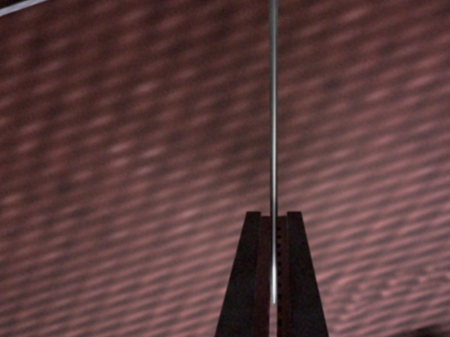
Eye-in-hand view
Query: Can you see if the white yarn strand is left of the fingertips?
Result: yes
Query: Find how much the white yarn strand is above or below the end effector axis, per the wrist camera.
Result: 7.3 centimeters up
Query: Please estimate how far the white yarn strand lies ahead of the gripper tips along its pointing axis.
Result: 2.7 centimeters
